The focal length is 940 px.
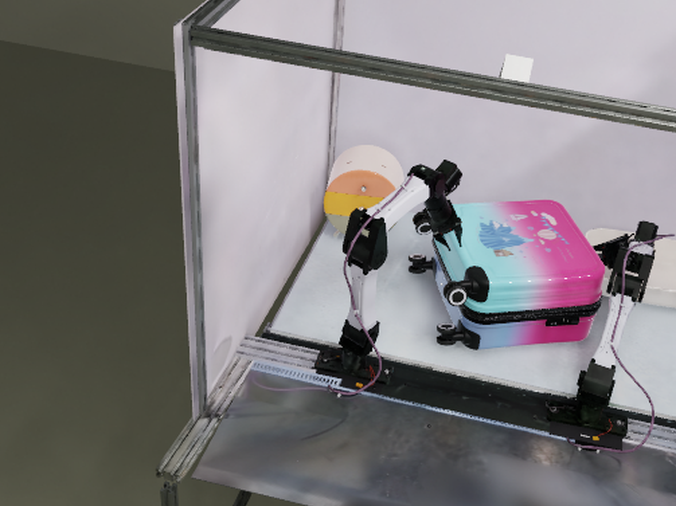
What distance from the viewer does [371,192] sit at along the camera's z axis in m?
2.837

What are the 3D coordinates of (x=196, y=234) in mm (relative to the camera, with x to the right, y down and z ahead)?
(-299, -40, 2019)

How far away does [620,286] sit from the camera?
235.6 cm

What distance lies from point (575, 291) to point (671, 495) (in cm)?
57.9

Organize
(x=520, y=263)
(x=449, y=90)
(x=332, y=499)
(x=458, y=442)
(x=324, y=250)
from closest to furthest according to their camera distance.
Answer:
(x=449, y=90) → (x=332, y=499) → (x=458, y=442) → (x=520, y=263) → (x=324, y=250)

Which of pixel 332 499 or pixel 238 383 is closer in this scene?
pixel 332 499

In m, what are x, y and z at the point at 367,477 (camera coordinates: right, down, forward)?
(0.069, 0.519, 2.185)

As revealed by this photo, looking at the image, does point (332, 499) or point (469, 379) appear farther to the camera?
point (469, 379)

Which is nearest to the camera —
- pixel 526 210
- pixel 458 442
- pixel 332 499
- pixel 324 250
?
pixel 332 499

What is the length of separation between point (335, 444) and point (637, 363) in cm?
89.2

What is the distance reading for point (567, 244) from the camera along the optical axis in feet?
8.452

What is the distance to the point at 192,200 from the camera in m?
1.967

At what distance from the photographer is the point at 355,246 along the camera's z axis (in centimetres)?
224.6

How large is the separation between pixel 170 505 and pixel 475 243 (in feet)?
3.399

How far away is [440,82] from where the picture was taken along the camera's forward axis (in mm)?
1651

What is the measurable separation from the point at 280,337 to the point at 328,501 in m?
0.593

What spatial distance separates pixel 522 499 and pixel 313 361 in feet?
2.189

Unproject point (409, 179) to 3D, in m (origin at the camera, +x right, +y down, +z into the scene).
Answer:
(0.174, -0.181, 2.298)

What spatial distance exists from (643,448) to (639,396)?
0.188 meters

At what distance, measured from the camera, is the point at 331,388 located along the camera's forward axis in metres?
2.406

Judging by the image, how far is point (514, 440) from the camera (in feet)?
7.537

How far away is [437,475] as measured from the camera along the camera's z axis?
219.6 centimetres
